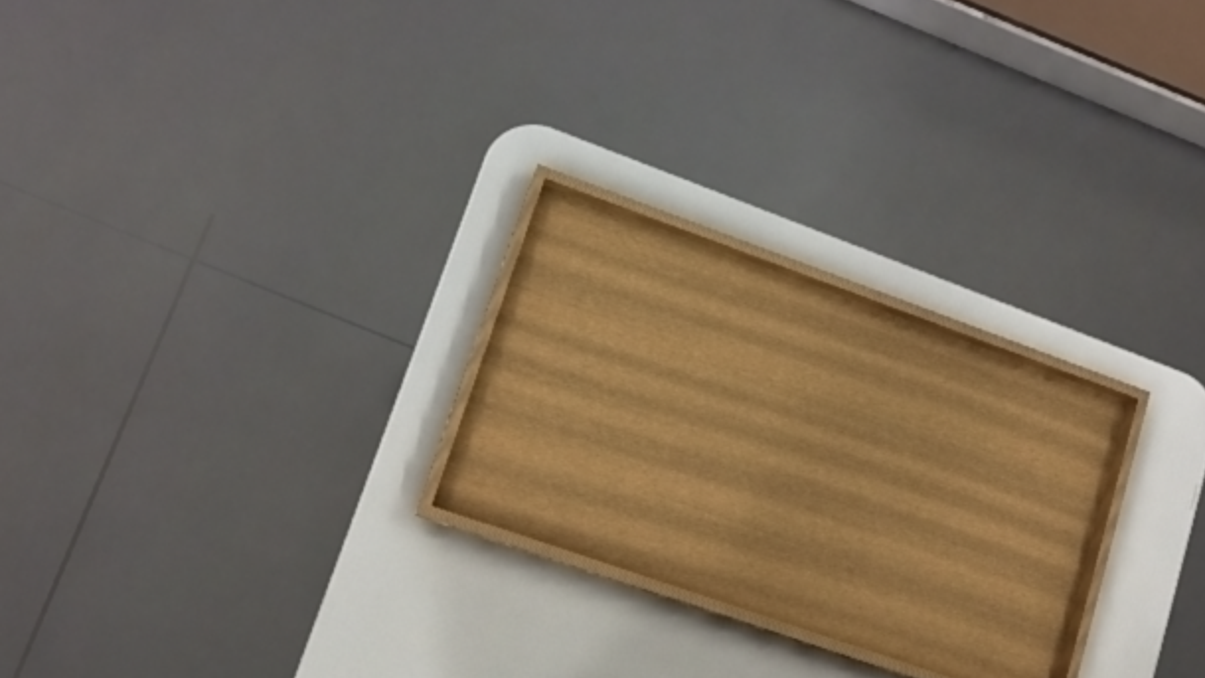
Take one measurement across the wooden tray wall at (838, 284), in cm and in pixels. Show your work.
Actual span ≈ 48.8 cm
Endpoints: (535, 172), (1147, 400)
Span in the image = √((1147 − 535)² + (400 − 172)²) = 653 px
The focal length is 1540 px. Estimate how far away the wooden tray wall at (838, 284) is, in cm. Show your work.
Depth = focal length × actual span ÷ span in the image = 1540 × 48.8 ÷ 653 = 115.1 cm
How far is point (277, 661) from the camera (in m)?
1.79
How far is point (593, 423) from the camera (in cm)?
108.8
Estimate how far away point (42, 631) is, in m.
1.74
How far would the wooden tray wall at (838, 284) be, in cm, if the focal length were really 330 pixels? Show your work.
Depth = focal length × actual span ÷ span in the image = 330 × 48.8 ÷ 653 = 24.7 cm
